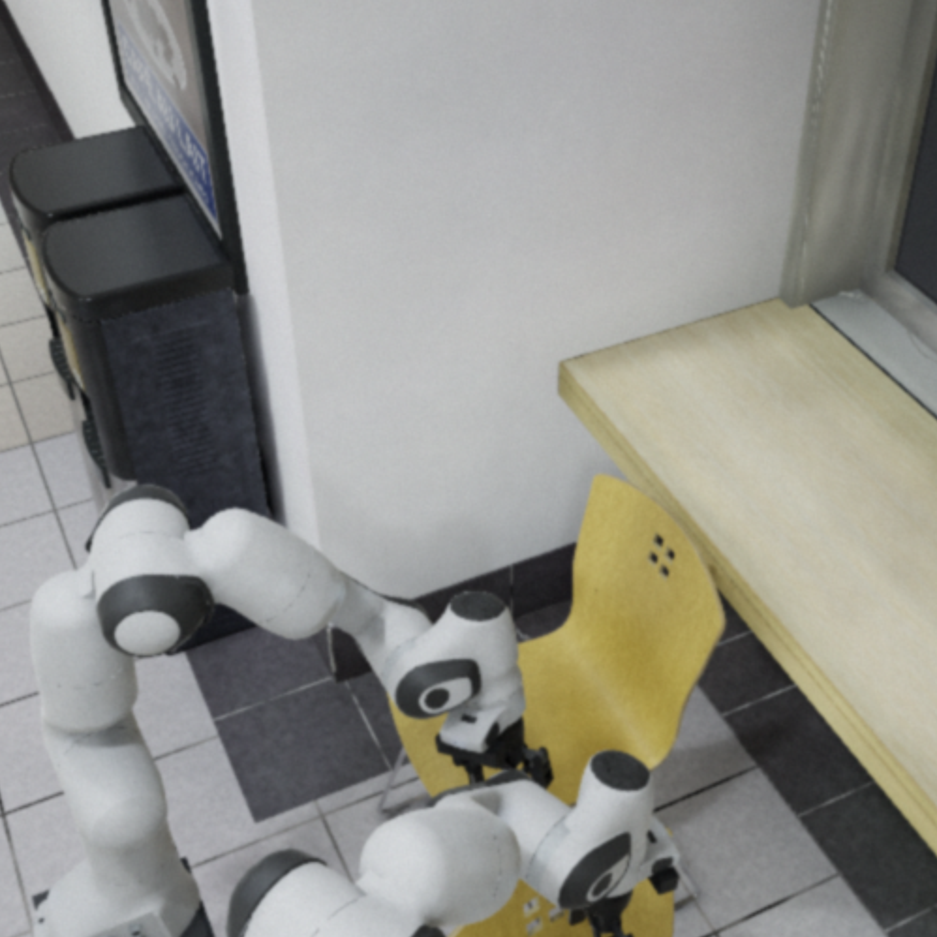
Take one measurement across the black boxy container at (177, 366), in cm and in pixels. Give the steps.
True size ~ 33.3 cm
Edges: (79, 389), (241, 352)
Apparent size = sqrt((241 - 79)**2 + (389 - 352)**2) = 166 px
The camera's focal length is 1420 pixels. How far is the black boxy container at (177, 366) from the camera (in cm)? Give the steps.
Depth = focal length * true size / apparent size = 1420 * 33.3 / 166 = 284.9 cm
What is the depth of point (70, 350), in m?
2.83
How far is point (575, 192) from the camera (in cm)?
273.9
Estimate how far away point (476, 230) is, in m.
2.68
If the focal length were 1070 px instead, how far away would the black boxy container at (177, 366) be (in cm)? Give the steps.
Depth = focal length * true size / apparent size = 1070 * 33.3 / 166 = 214.6 cm
